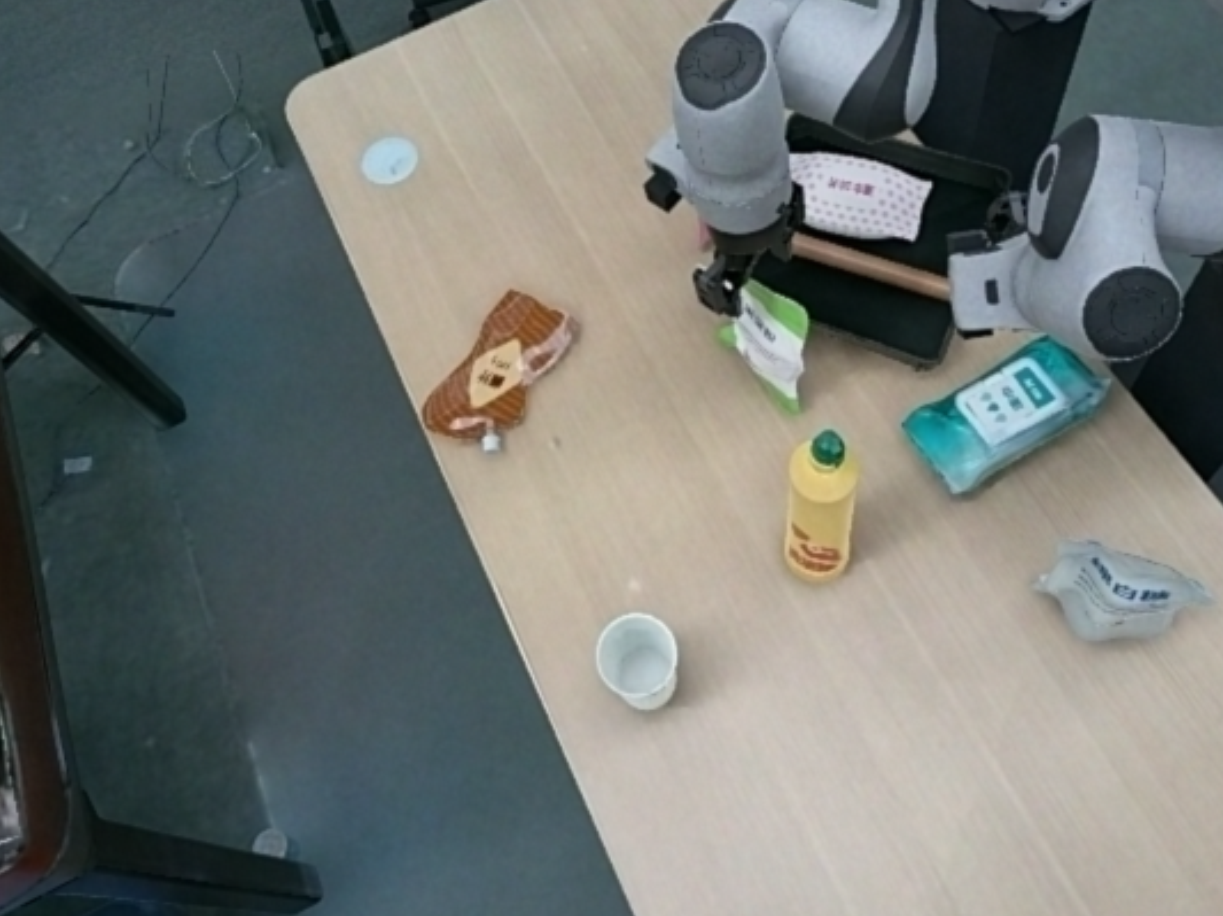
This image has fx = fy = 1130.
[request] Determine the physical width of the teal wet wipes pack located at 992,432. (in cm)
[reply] Around 9.2 cm, I'd say.
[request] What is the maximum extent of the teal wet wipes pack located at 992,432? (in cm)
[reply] 20.4 cm.
